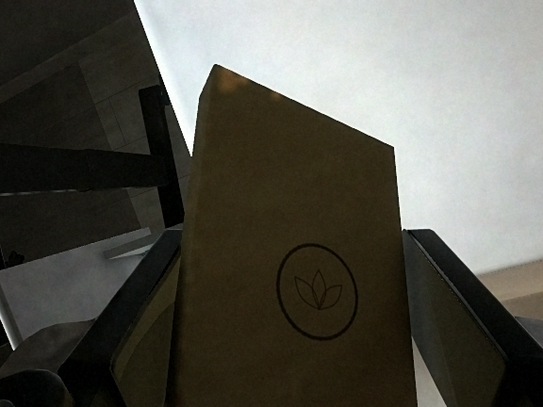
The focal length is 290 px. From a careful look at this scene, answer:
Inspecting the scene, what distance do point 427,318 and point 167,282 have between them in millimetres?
53

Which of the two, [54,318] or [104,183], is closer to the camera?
[54,318]

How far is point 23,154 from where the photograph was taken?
1.943ft

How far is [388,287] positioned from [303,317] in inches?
0.83

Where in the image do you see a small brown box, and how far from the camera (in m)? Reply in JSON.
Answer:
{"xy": [318, 204], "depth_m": 0.060}

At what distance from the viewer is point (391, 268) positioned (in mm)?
63

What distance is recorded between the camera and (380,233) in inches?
2.49

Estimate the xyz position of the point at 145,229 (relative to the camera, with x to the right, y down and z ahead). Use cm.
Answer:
(-22.4, 4.6, 52.8)

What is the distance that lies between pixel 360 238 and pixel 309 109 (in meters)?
0.03

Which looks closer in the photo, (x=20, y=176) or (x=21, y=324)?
(x=21, y=324)

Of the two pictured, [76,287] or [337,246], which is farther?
[76,287]

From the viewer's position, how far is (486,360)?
41 mm

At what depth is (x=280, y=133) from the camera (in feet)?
0.20

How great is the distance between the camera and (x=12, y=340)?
12.49 inches

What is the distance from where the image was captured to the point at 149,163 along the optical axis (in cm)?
95.4

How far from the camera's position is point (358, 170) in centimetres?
6.4

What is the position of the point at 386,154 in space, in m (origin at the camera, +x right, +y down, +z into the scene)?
(0.028, -0.012, 0.068)

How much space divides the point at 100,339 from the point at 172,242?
0.03 m
